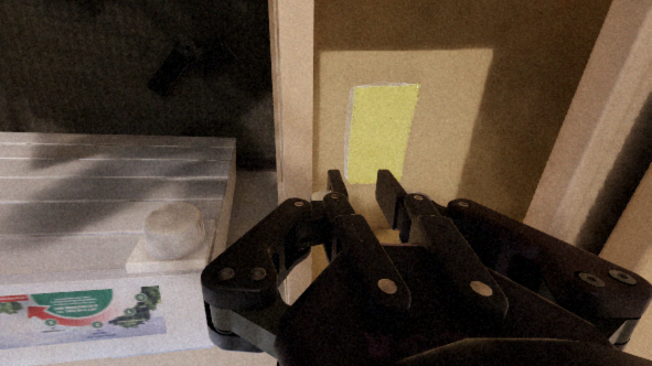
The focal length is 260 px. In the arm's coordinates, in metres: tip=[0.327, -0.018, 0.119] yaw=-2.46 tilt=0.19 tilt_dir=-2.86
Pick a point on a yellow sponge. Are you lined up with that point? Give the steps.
Yellow sponge: pixel (387, 138)
Going straight down, the gripper lands at: (315, 124)
Error right in the image ≈ 0.079 m
Error up in the image ≈ -0.014 m
Image right, in the arm's axes = (cos(yaw), sin(yaw)) = (cos(-2.46), sin(-2.46)) = (-0.777, -0.630)
Image up, in the arm's axes = (-sin(yaw), cos(yaw)) = (0.630, -0.777)
Move = error right · image right + error up · image up = 0.079 · (-0.777, -0.630) + (-0.014) · (0.630, -0.777) = (-0.070, -0.039) m
Goal = tip + move = (0.327, -0.018) + (-0.070, -0.039) = (0.257, -0.057) m
Distance to move = √((-0.070)² + (-0.039)²) = 0.080 m
Lined up (within 0.02 m)? 0.080 ≥ 0.02, so no
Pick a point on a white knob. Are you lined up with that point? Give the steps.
White knob: pixel (178, 226)
Going straight down, the gripper lands at: (315, 124)
Error right in the image ≈ -0.156 m
Error up in the image ≈ -0.096 m
Image right, in the arm's axes = (cos(yaw), sin(yaw)) = (cos(-2.46), sin(-2.46)) = (-0.777, -0.630)
Image up, in the arm's axes = (-sin(yaw), cos(yaw)) = (0.630, -0.777)
Move = error right · image right + error up · image up = -0.156 · (-0.777, -0.630) + (-0.096) · (0.630, -0.777) = (0.061, 0.173) m
Goal = tip + move = (0.327, -0.018) + (0.061, 0.173) = (0.388, 0.155) m
Distance to move = √(0.061² + 0.173²) = 0.183 m
Lined up (within 0.02 m)? 0.183 ≥ 0.02, so no
